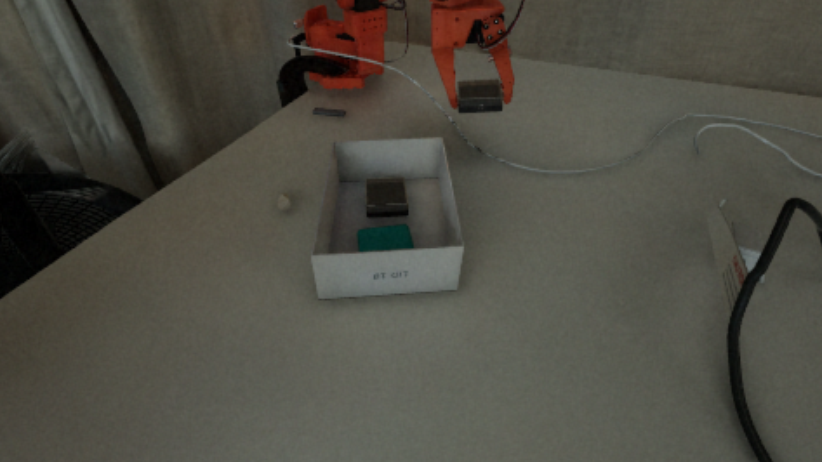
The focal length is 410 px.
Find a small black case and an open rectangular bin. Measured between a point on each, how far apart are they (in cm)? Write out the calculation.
Small black case: at (386, 190), depth ≈ 41.0 cm
Open rectangular bin: at (431, 193), depth ≈ 43.2 cm
Gap across the image ≈ 4.7 cm
Depth gap = 43.2 - 41.0 = 2.2 cm
Distance = √(gap across the image² + depth gap²) = √(4.7² + 2.2²) = 5.2 cm
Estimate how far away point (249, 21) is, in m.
1.016
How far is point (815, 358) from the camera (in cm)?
29.3
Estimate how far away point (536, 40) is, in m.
0.712
